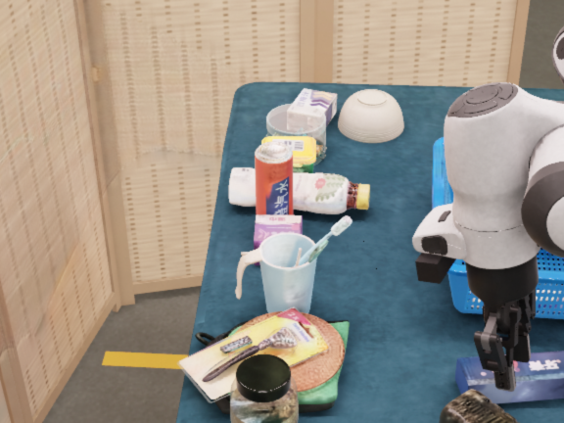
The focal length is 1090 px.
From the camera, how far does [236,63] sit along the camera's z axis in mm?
2407

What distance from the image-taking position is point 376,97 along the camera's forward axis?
6.223 feet

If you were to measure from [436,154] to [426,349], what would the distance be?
13.36 inches

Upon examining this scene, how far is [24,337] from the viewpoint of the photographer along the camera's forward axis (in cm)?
225.4

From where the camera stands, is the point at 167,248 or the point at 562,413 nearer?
the point at 562,413

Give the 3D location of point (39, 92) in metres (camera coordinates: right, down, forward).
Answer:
(-0.479, -0.235, 2.161)

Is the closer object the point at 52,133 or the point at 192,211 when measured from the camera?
the point at 52,133

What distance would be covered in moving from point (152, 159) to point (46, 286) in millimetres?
395

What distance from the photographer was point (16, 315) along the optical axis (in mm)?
2204

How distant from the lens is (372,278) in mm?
1585

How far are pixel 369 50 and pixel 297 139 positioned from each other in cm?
74.7

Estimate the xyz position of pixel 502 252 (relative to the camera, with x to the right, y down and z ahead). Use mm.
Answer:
(223, 41, 1090)

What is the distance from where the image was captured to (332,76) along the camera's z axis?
2.46m

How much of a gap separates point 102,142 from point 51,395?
57.0 centimetres

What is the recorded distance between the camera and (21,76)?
6.834 ft

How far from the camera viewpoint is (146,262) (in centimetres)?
267.8

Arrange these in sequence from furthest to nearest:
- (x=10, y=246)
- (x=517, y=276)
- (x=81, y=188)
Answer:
1. (x=81, y=188)
2. (x=10, y=246)
3. (x=517, y=276)
